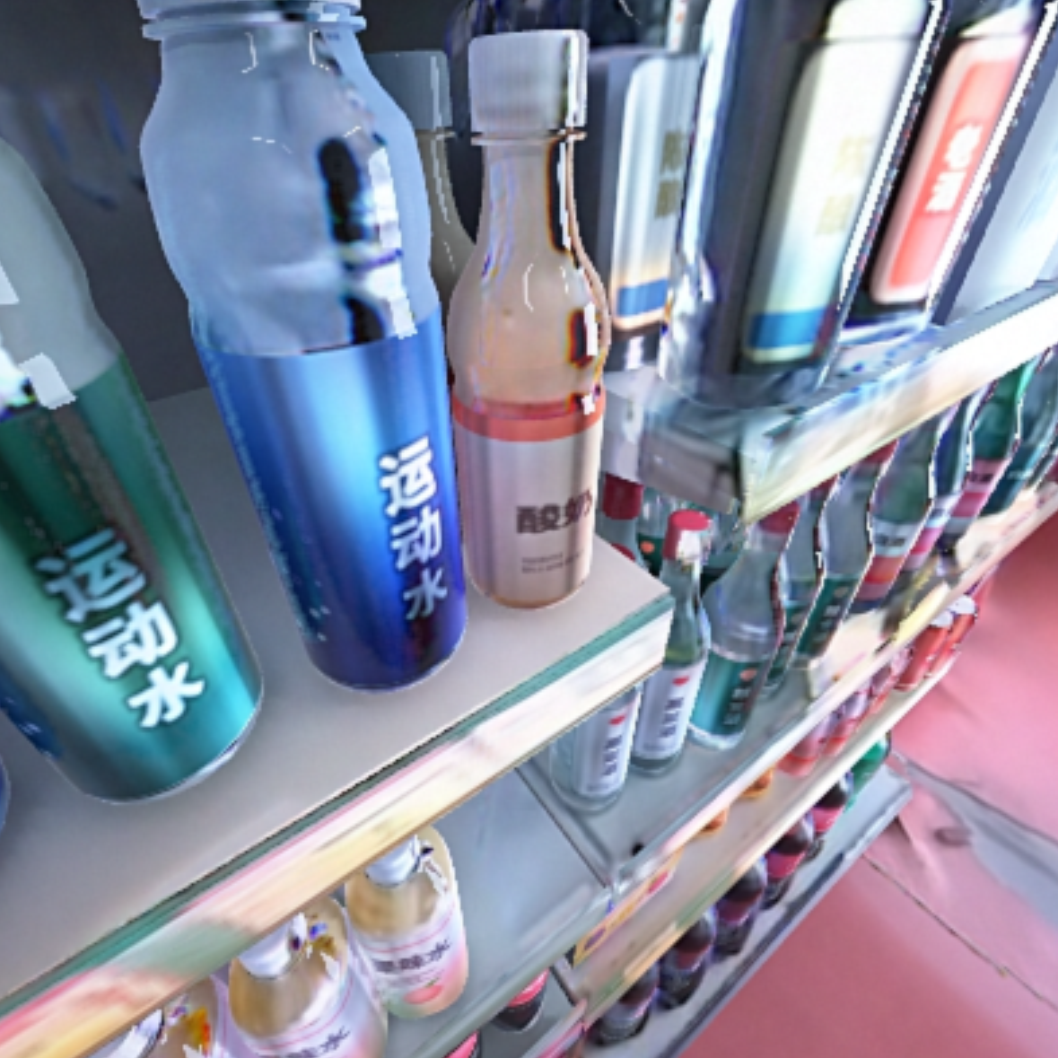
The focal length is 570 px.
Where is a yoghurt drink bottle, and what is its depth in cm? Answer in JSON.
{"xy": [523, 84], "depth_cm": 13.9}
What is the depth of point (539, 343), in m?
0.17
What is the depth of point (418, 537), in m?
0.17
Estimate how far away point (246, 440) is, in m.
0.15
